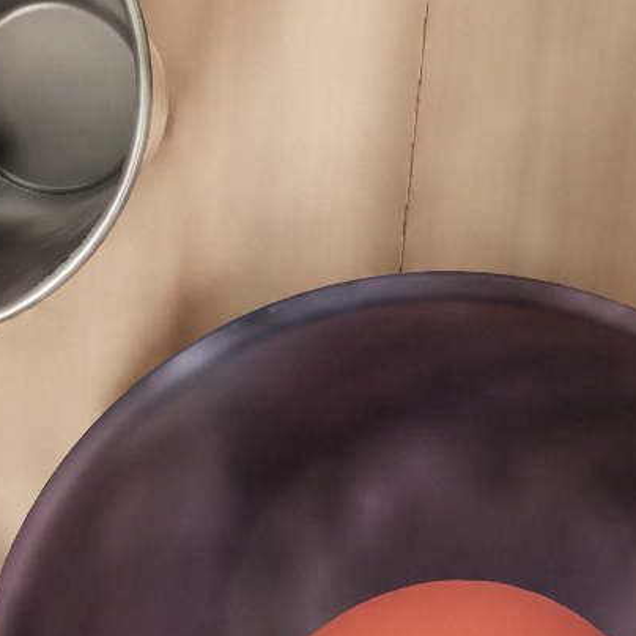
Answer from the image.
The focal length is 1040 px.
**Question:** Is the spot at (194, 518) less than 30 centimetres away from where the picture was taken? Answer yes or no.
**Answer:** yes

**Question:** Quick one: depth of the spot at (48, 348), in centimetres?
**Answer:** 22.4 centimetres

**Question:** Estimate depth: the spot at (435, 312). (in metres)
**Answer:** 0.178 metres

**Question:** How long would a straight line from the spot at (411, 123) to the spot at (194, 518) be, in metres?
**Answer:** 0.092 metres

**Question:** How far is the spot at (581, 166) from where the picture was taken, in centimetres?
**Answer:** 21.0 centimetres

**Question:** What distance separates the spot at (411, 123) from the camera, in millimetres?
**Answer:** 211 millimetres

